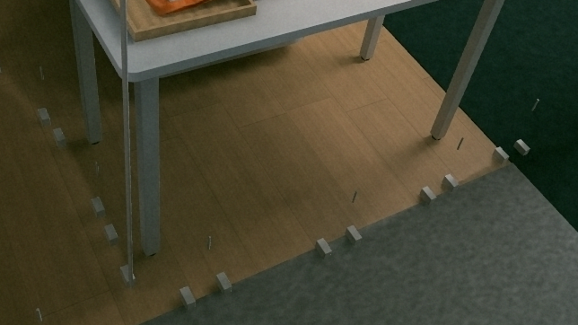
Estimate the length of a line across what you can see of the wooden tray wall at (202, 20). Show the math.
Physical size ≈ 26.1 cm
Endpoints: (133, 36), (253, 10)
Size in the image = sqrt((253 - 133)^2 + (36 - 10)^2) = 123 px
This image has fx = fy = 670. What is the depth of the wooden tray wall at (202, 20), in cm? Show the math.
Distance from the camera = focal length * physical size / size in the image = 670 * 26.1 / 123 = 142.2 cm
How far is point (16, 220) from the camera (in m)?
1.861
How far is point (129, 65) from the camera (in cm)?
129.0
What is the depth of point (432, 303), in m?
1.898
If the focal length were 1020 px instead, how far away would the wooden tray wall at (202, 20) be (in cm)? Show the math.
Distance from the camera = focal length * physical size / size in the image = 1020 * 26.1 / 123 = 216.4 cm
